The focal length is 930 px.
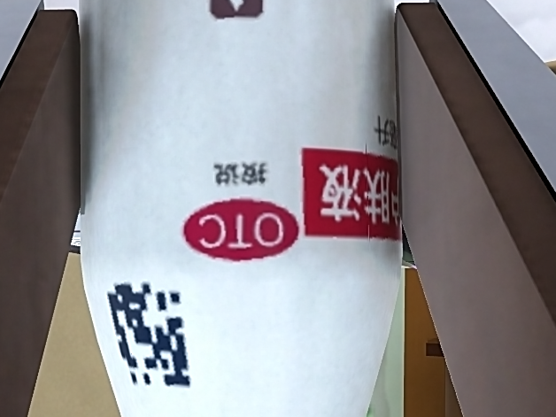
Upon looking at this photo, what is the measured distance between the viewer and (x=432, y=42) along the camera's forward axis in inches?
2.77

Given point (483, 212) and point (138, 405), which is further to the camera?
point (138, 405)

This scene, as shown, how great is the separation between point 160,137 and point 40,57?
0.035 ft

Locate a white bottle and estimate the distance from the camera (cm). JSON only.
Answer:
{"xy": [271, 210], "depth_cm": 6.8}

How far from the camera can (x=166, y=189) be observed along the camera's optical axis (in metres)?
0.069

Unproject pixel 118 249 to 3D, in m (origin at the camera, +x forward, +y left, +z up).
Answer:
(0.071, 0.012, -0.003)

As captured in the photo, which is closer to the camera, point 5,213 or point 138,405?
point 5,213

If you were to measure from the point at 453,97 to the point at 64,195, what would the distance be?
0.029m

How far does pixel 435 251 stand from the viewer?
6.5 centimetres

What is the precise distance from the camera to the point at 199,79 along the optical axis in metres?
0.069

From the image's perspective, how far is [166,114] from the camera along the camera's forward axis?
69 millimetres

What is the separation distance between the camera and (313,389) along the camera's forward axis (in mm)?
71

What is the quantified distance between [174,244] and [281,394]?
1.4cm

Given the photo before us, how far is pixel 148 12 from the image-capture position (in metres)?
0.071

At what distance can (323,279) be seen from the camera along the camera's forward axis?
70 mm

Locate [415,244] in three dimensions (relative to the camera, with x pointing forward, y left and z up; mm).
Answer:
(72, -10, -3)
